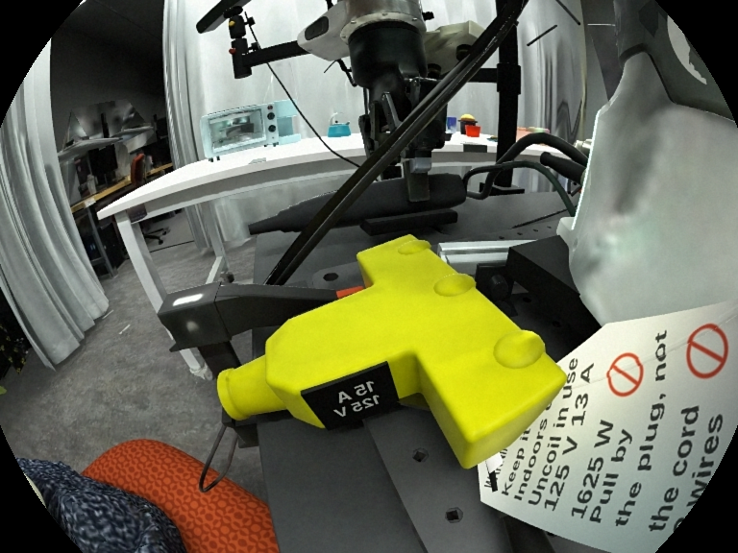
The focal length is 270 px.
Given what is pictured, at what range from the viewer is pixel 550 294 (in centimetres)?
10.5

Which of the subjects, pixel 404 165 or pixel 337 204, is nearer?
pixel 337 204

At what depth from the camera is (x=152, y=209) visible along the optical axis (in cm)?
58.5

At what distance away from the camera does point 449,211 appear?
0.26 m

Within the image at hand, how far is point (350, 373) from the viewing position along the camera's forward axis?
0.255 ft

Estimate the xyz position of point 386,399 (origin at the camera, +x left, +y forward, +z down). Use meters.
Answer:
(-0.006, 0.086, 0.042)

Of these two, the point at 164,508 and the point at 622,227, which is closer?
the point at 622,227

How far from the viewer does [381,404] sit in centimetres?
8.7

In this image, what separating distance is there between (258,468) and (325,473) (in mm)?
859

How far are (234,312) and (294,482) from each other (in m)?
0.08

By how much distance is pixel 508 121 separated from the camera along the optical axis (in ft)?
1.16

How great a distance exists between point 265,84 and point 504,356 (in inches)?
83.82

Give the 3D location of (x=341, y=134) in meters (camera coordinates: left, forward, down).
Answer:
(0.132, 1.198, -0.684)

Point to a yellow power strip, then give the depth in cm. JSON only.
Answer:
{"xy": [405, 319], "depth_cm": 9.0}

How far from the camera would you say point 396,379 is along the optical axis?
84 mm

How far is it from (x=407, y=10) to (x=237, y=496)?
59.6 cm

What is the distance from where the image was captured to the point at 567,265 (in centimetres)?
10.8

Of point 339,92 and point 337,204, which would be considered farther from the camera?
point 339,92
